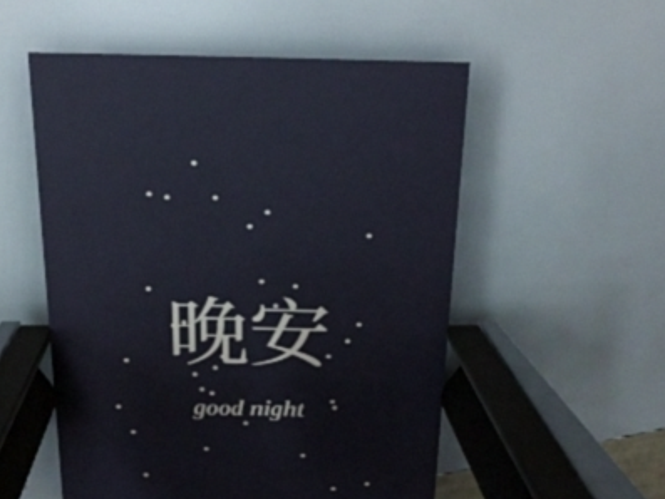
- How far back from the lens is the dark postcard at (300, 277)?
- Roughly 18.0 cm.
- Say the depth of the spot at pixel (76, 101).
- Roughly 15.8 cm.
- Tell which is farther away: the spot at pixel (362, 496) or the spot at pixel (489, 392).
- The spot at pixel (362, 496).
- What depth does the camera see the spot at pixel (108, 382) at?
- Roughly 18.4 cm.
- Estimate how far from the lens the spot at pixel (66, 223) is.
- Roughly 16.8 cm.
